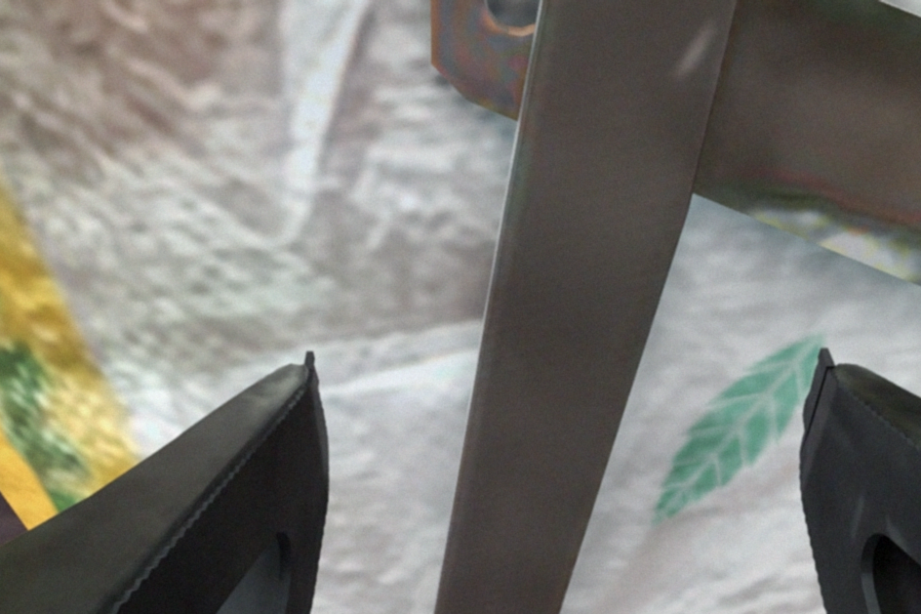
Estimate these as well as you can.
How far off are the gripper fingertips from point (134, 369) in centimeters? Round it.
8
From fingertips to point (576, 459), what's the distance in centimeters? Round it.
4
Do we move right or left to line up with point (169, 217)?
left
